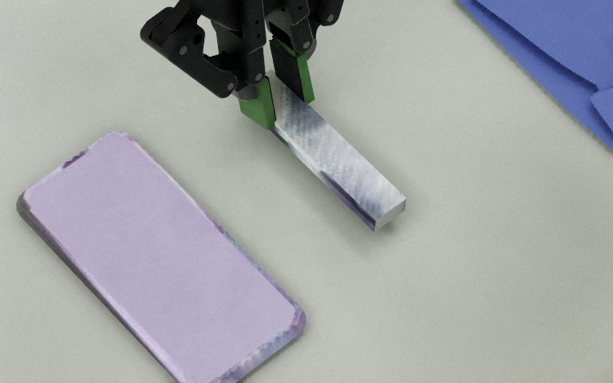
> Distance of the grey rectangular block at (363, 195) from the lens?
1.3 m.
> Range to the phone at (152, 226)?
1.3 m.
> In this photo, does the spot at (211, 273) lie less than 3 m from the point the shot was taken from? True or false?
True.
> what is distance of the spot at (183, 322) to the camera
1.2 m.
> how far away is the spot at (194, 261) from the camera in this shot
1.2 m.
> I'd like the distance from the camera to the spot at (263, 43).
1.2 m.
